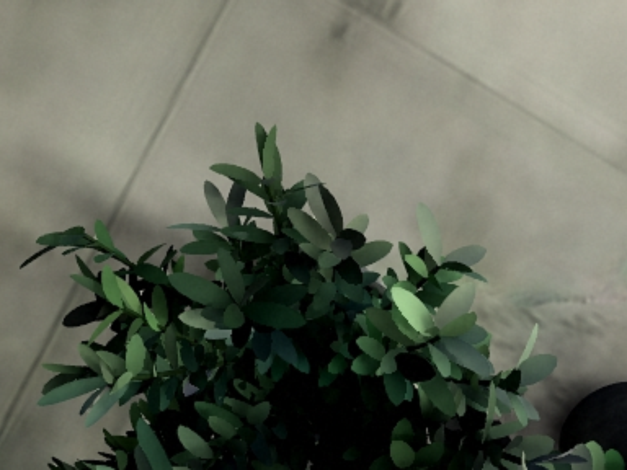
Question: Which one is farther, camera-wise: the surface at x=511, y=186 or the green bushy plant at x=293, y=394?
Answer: The surface at x=511, y=186.

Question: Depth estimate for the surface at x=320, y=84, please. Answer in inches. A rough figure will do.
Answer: 10 inches.

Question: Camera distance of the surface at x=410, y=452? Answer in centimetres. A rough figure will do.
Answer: 13 centimetres.

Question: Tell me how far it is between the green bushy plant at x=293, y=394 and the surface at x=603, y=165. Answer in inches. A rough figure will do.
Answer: 6 inches.

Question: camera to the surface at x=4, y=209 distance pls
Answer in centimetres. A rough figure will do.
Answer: 26 centimetres.

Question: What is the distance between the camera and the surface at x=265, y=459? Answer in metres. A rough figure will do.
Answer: 0.16 metres.

